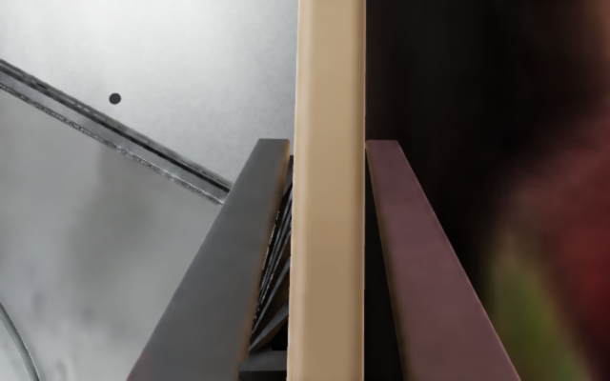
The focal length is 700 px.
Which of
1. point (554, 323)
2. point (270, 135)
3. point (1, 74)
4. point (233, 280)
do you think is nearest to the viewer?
point (233, 280)

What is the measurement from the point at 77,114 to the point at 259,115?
240mm

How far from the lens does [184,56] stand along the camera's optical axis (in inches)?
22.58

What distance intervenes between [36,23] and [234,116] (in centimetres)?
18.5

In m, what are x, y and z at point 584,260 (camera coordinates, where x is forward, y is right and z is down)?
(0.089, 0.035, 0.009)

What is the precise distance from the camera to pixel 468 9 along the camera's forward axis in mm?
110

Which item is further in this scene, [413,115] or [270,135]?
[270,135]

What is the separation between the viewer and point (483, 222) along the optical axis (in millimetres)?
96

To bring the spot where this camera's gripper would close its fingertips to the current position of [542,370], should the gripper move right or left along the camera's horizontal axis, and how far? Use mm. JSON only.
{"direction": "right", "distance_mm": 26}

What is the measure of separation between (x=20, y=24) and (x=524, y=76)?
1.835 feet

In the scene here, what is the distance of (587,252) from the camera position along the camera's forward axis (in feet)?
0.29

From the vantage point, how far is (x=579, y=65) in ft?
0.33

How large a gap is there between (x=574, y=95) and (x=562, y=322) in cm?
3.3

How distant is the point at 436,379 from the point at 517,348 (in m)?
0.05

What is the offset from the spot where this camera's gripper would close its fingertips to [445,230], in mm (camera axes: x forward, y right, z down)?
(13, 17, 2)

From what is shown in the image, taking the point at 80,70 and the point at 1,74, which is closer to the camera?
the point at 80,70

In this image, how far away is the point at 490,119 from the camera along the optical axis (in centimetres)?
10.5

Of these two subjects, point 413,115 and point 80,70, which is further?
point 80,70

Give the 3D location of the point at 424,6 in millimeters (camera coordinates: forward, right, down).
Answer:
(111, 19, -29)

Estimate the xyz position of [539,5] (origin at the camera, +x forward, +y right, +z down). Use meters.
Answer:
(0.108, 0.036, -0.028)

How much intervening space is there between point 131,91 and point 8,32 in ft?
0.38

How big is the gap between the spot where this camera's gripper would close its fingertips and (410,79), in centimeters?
3.2

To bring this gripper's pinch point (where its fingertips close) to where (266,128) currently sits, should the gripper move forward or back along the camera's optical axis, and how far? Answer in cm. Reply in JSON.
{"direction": "forward", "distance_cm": 47.2}

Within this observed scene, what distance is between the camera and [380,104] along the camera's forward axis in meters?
0.10

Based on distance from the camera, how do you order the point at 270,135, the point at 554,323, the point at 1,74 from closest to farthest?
1. the point at 554,323
2. the point at 270,135
3. the point at 1,74

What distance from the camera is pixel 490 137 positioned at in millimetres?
104

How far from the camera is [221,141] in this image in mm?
556
